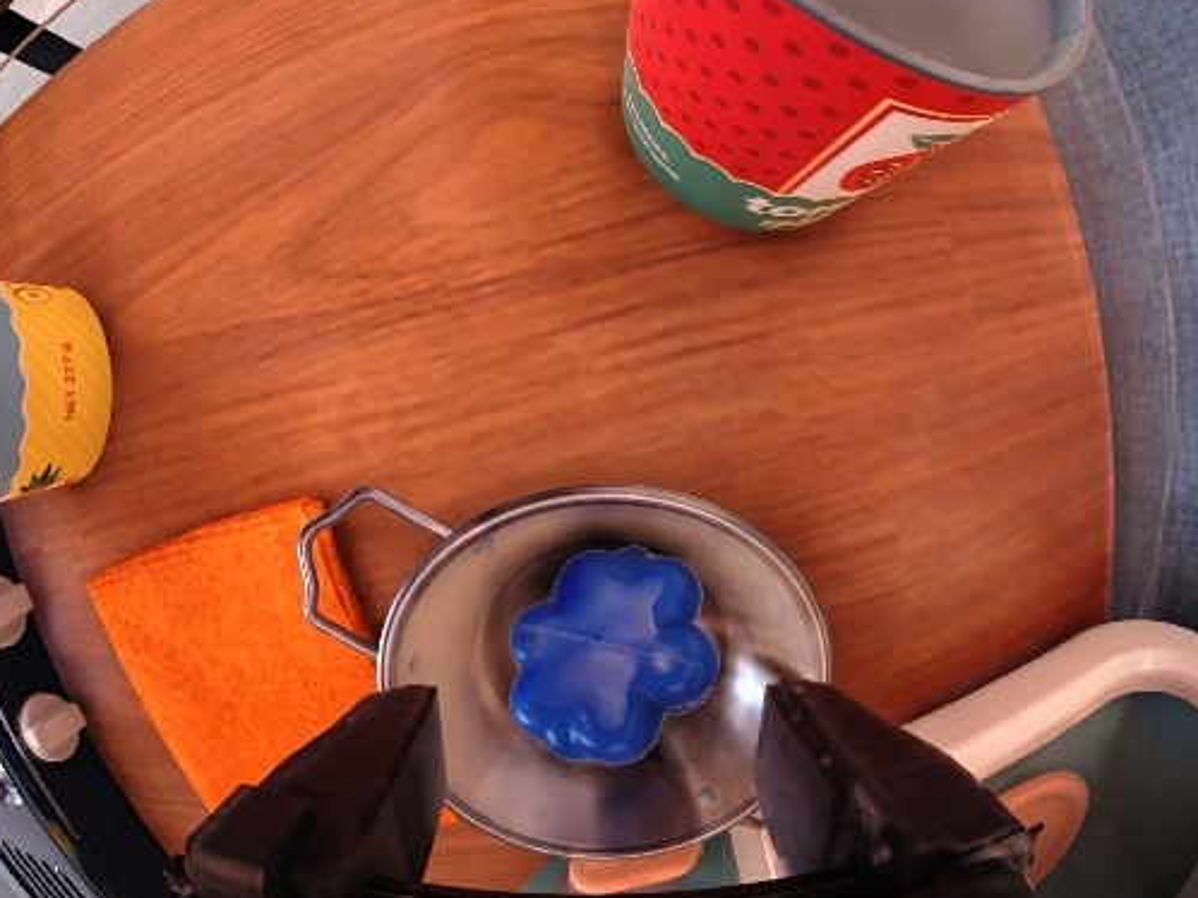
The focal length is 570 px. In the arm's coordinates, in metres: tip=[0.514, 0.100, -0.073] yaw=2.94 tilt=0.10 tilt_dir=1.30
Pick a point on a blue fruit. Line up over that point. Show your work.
Blue fruit: at (635, 673)
Going straight down, the gripper lands at: (600, 712)
Error right in the picture ≈ 0.006 m
Error up in the picture ≈ 0.007 m
Picture right, in the arm's axes = (cos(yaw), sin(yaw)) = (cos(2.94), sin(2.94)) = (-0.980, 0.200)
Picture up, in the arm's axes = (-sin(yaw), cos(yaw)) = (-0.200, -0.980)
Move = error right × picture right + error up × picture up = 0.006 × (-0.980, 0.200) + 0.007 × (-0.200, -0.980) = (-0.007, -0.006) m
Goal = tip + move = (0.514, 0.100) + (-0.007, -0.006) = (0.507, 0.094) m
Distance to move = √((-0.007)² + (-0.006)²) = 0.009 m
Already lined up (within 0.02 m)? 0.009 < 0.02, so yes
